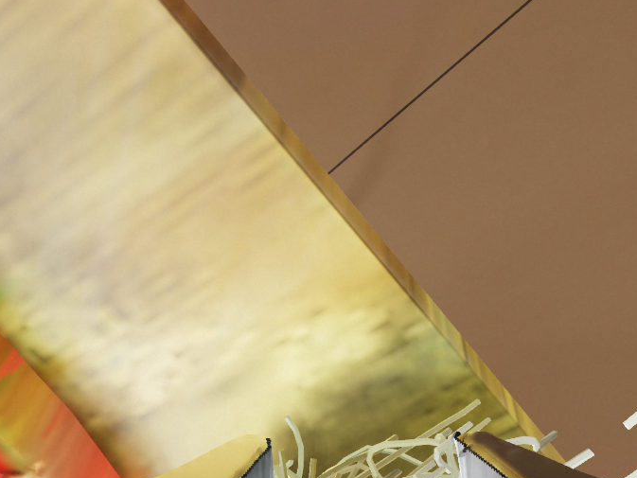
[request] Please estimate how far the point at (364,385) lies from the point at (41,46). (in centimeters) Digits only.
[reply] 14.2
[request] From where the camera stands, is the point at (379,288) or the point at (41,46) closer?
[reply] point at (41,46)
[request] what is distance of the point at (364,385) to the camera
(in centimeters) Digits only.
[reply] 27.1
